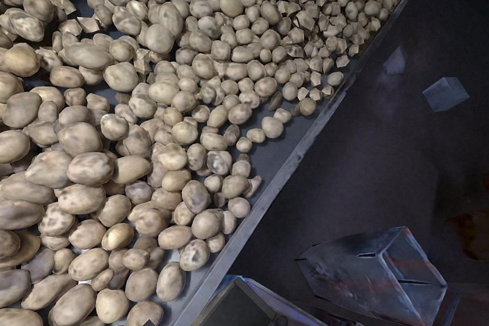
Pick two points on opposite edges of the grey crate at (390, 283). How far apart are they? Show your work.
True span: about 36.9 cm
Edges: (359, 313), (383, 228)
Span in pixels = sqrt((383 - 359)^2 + (313 - 228)^2) = 88 px
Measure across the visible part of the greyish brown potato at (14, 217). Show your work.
True span: about 4.1 cm
Edges: (14, 199), (14, 229)
Span in pixels = 229 - 199 = 30 px
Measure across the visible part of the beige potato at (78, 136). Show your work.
True span: about 4.8 cm
Edges: (73, 123), (84, 152)
Span in pixels = sqrt((84 - 73)^2 + (152 - 123)^2) = 31 px
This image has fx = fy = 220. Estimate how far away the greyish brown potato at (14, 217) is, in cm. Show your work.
Distance from the camera = focal length * true span / span in pixels = 220 * 4.1 / 30 = 30.1 cm
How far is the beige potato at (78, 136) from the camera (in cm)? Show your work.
Distance from the camera = focal length * true span / span in pixels = 220 * 4.8 / 31 = 34.1 cm
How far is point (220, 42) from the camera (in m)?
0.530
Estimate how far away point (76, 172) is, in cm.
31.1
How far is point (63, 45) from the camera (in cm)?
42.5
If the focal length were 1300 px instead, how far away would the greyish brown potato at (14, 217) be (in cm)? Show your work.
Distance from the camera = focal length * true span / span in pixels = 1300 * 4.1 / 30 = 177.7 cm
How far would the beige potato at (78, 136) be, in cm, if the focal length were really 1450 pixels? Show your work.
Distance from the camera = focal length * true span / span in pixels = 1450 * 4.8 / 31 = 224.5 cm
